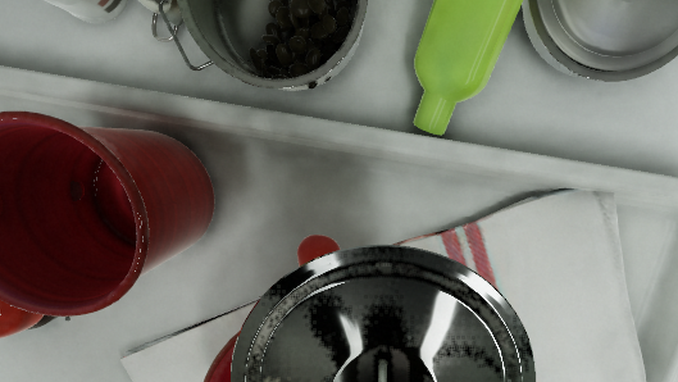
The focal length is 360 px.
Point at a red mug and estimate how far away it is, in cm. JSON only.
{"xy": [42, 231], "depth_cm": 19.6}
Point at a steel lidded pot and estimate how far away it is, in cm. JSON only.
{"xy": [531, 5], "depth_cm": 19.0}
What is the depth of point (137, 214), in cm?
15.4
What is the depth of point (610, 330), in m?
0.232
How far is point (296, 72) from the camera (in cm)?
19.8
